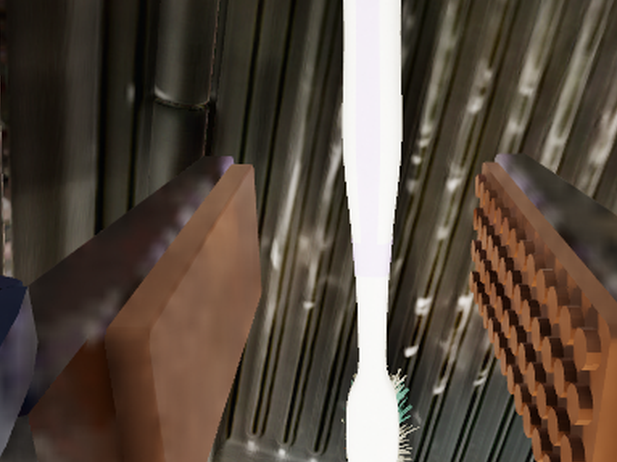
Can you estimate how far the surface at (x=132, y=89) is from the surface at (x=297, y=197), in centimeters? Number only.
4.2
How far is it from the surface at (x=508, y=108) over to the surface at (x=192, y=61), in centimeters? Number only.
6.6
From the viewpoint of this shot, is the surface at (x=297, y=197) under 9 centimetres away?
no
Tell me the distance from the viewpoint to the surface at (x=60, y=89). [centimeters] Number only.
13.8
